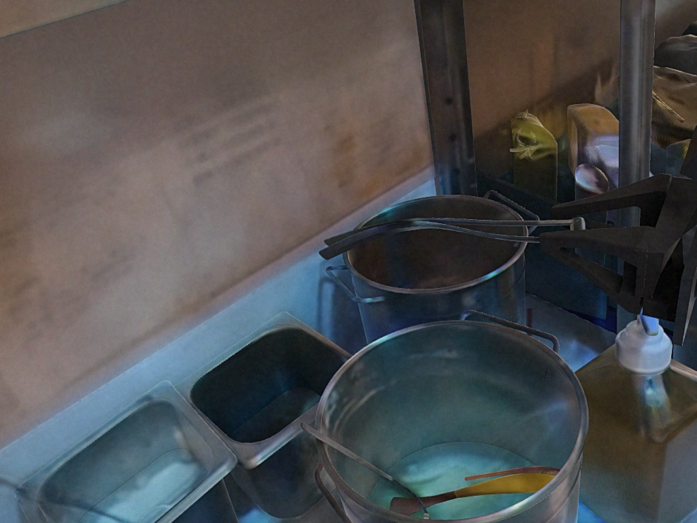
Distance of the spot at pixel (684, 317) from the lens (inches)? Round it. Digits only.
14
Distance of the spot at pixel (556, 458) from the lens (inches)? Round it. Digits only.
22
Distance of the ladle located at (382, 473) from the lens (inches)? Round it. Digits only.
20
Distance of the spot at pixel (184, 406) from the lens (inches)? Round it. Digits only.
24
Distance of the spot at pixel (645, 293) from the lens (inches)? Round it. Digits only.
15
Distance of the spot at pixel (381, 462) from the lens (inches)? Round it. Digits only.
25
